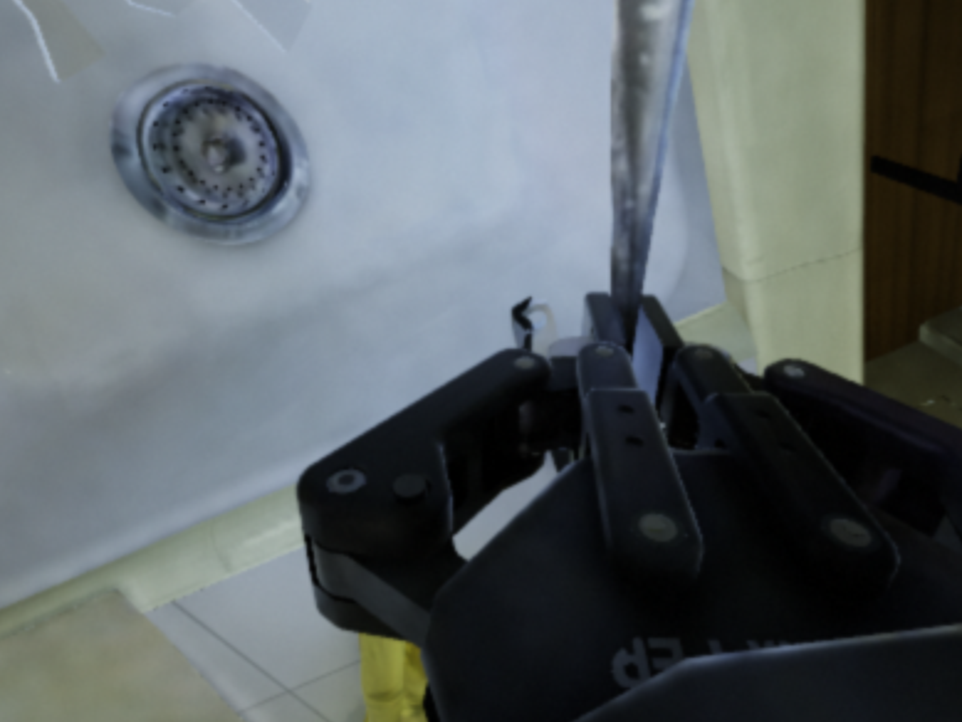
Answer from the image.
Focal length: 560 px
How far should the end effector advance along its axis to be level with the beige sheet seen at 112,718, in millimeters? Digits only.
36
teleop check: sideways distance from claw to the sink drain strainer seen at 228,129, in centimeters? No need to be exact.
22 to the left
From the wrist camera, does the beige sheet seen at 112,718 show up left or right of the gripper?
left
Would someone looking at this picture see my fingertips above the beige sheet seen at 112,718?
yes
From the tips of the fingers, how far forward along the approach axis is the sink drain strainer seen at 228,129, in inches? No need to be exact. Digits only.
9
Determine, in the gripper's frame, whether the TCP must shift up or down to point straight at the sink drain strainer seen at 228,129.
up
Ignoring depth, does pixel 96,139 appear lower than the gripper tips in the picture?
no
